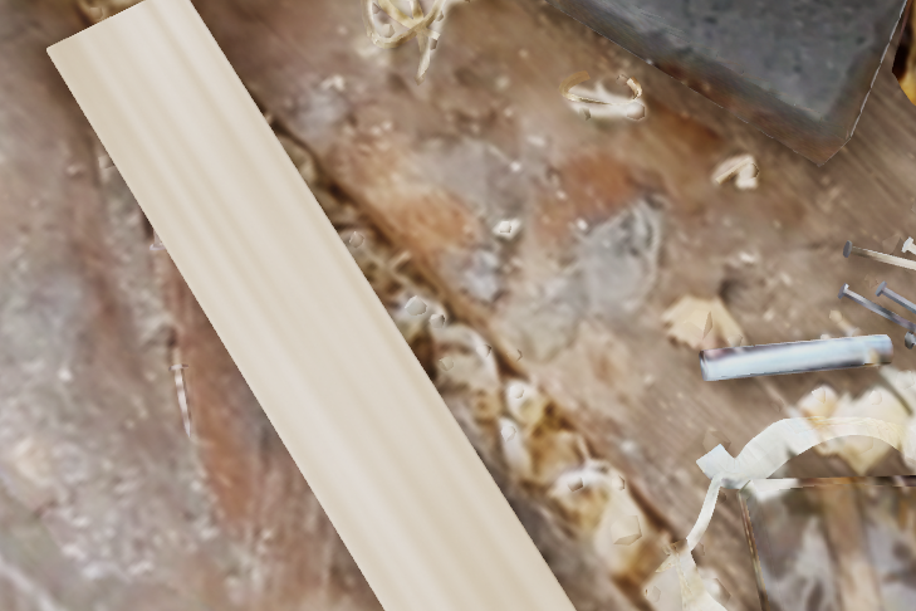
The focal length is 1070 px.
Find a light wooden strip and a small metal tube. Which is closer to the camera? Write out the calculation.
Light wooden strip: at (483, 568), depth ≈ 23.1 cm
Small metal tube: at (802, 353), depth ≈ 26.4 cm
Depths: 23.1 < 26.4
Closer to the camera: light wooden strip
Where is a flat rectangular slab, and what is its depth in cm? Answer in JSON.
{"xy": [873, 568], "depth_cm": 25.3}
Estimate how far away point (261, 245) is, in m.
0.242
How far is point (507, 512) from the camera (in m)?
0.235
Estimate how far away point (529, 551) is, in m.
0.233
